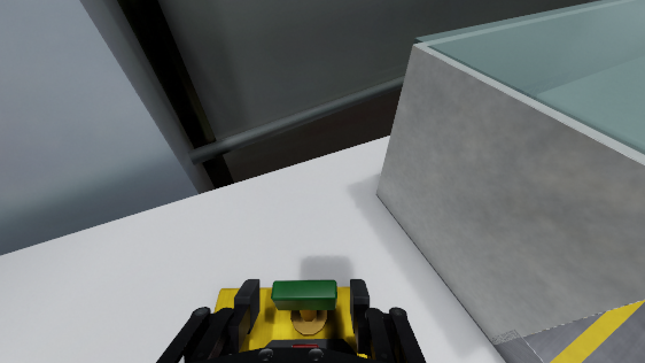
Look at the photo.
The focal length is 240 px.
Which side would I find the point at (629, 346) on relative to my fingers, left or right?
right

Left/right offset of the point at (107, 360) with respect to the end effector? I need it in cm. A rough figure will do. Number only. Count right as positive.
-14

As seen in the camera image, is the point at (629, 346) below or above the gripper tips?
below

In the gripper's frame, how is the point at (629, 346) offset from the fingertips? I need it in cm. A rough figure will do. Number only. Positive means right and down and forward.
20, 4, 2

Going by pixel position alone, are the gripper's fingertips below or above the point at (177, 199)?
below

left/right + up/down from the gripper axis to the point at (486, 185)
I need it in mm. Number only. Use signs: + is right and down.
104, -60

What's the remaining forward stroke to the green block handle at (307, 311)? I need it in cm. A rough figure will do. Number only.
1

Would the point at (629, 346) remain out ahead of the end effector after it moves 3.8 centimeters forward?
no

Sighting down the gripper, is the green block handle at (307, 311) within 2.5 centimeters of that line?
yes

